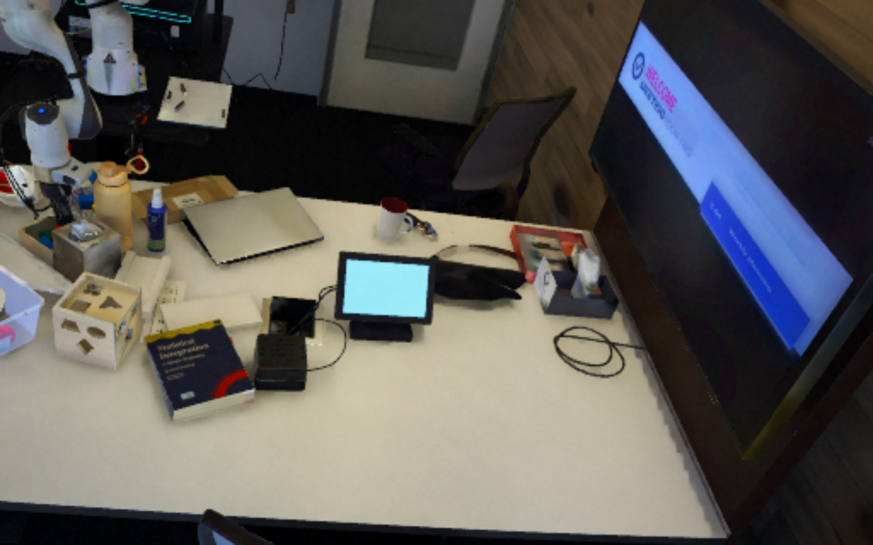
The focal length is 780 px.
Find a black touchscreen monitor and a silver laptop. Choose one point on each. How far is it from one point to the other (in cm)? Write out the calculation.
Black touchscreen monitor: pixel (372, 292), depth ≈ 201.6 cm
Silver laptop: pixel (253, 218), depth ≈ 227.3 cm
Difference in the image plane ≈ 42.2 cm
Depth difference = 227.3 - 201.6 = 25.7 cm
Straight-line distance = sqrt(difference in the image plane^2 + depth difference^2) = sqrt(42.2^2 + 25.7^2) = 49.4 cm
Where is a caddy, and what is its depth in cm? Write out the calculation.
Pixel: (553, 286)
Opposite edges: (534, 281), (615, 308)
Size in pixels = sqrt((615 - 534)^2 + (308 - 281)^2) = 85 px
Real size ≈ 25.2 cm
Depth = focal length * real size / size in pixels = 780 * 25.2 / 85 = 231.2 cm
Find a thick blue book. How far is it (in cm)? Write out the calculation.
Pixel: (186, 355)
Opposite edges: (157, 381), (240, 360)
Size in pixels = sqrt((240 - 157)^2 + (381 - 360)^2) = 86 px
Real size ≈ 18.6 cm
Depth = focal length * real size / size in pixels = 780 * 18.6 / 86 = 168.7 cm
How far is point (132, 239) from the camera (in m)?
2.099
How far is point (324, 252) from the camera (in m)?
2.292
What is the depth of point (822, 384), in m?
1.561
